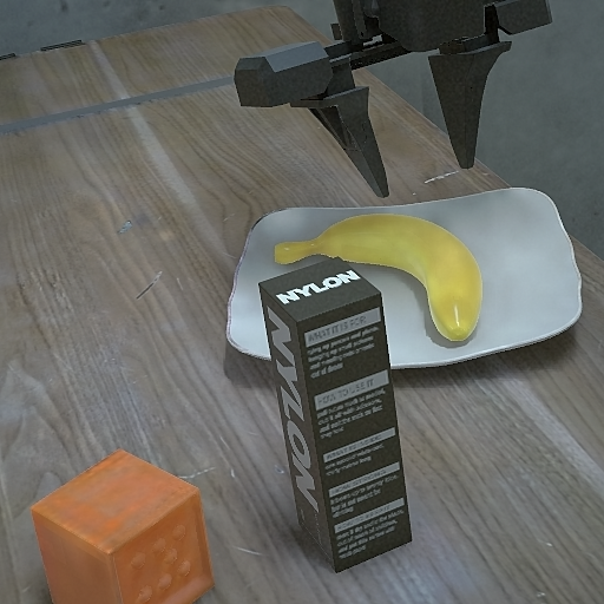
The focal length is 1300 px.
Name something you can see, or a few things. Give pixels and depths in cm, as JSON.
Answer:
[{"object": "yellow banana", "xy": [398, 248], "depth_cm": 81.5}, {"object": "orange block", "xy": [139, 555], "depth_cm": 55.6}, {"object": "black box", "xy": [334, 382], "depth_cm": 55.8}]

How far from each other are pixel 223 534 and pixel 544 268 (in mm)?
287

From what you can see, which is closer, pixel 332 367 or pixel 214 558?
pixel 332 367

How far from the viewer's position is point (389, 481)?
1.935ft

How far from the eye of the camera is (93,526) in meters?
0.56

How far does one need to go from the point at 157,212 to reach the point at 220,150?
0.395 ft

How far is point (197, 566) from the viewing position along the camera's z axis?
0.59 m

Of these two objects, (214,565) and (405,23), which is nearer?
(214,565)

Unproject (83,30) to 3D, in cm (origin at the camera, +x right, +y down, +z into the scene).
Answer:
(-23.5, -29.2, 139.7)

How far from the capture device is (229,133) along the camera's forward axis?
3.620 ft

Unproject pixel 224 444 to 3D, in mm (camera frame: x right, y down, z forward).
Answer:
(-41, 76, 697)

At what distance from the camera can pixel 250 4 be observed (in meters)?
1.44

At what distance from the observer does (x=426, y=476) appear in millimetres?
651

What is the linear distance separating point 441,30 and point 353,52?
0.08 meters

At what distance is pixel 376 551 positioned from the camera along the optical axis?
1.969 feet

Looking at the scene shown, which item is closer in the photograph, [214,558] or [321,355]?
[321,355]

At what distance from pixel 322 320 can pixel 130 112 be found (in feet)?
2.23

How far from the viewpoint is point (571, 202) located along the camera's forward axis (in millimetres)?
1674
